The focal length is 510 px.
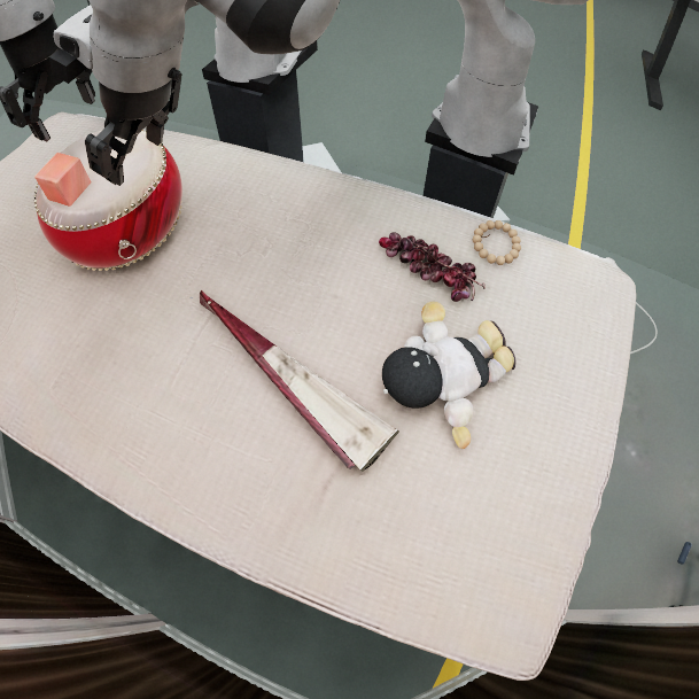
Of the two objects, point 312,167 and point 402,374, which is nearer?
point 402,374

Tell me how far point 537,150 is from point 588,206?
1.029 feet

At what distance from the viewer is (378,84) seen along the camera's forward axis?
198.1 cm

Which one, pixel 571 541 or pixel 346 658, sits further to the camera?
pixel 346 658

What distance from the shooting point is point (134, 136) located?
471 millimetres

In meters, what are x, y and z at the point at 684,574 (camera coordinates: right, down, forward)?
(0.940, 0.636, 1.120)

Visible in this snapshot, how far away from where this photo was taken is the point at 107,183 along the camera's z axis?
62.8 centimetres

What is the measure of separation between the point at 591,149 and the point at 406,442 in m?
1.797

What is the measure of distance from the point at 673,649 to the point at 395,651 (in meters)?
0.674

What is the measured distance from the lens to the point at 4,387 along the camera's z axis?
0.623 meters

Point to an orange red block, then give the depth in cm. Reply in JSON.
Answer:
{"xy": [67, 186], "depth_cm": 58.5}

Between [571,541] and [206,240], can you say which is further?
[206,240]

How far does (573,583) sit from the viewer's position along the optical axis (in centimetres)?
53.2

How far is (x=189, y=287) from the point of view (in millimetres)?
705

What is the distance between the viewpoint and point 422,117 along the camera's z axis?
1879 mm

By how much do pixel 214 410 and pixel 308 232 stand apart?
30.5 centimetres

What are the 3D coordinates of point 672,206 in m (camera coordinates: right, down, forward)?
(1.311, -0.543, 1.714)

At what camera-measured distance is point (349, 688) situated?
1.020 meters
